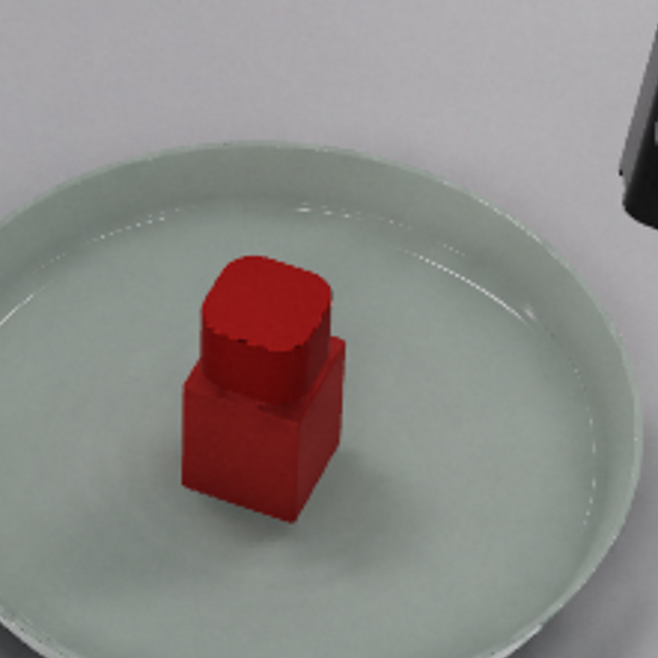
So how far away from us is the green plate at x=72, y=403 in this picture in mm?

988 mm

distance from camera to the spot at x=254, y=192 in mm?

1031 mm

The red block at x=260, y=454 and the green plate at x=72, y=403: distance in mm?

62 mm

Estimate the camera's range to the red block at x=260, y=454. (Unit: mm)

949 mm

